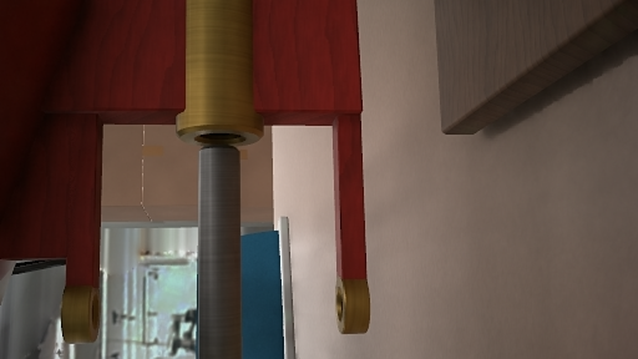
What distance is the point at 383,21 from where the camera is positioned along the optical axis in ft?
1.408

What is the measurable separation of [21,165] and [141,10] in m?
0.045

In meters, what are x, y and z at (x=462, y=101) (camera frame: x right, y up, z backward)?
(0.050, 0.027, -0.240)

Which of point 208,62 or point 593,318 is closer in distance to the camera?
point 208,62

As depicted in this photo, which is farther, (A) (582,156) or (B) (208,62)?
(A) (582,156)

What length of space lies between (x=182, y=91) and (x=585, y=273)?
0.389ft

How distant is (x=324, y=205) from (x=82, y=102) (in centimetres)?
52.9

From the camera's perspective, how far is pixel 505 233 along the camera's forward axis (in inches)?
9.62

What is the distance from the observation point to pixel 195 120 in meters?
0.158

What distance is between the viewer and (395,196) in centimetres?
40.0

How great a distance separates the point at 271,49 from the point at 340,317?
0.217ft

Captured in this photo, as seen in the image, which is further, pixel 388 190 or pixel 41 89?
pixel 388 190

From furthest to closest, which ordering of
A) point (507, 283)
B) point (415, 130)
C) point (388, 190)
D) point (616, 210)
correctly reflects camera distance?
point (388, 190), point (415, 130), point (507, 283), point (616, 210)

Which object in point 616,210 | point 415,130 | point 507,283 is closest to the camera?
point 616,210

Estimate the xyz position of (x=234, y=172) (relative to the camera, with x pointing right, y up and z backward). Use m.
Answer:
(-0.020, 0.002, -0.163)

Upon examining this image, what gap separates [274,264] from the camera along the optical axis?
103.3 cm

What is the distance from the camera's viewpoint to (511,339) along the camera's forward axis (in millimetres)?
239

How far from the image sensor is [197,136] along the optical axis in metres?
0.167

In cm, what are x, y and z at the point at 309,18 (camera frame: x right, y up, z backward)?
(-0.2, 3.9, -16.8)

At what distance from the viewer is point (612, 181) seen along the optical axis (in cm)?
17.7

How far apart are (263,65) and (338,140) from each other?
2.5 centimetres

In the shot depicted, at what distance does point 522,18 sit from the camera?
192mm
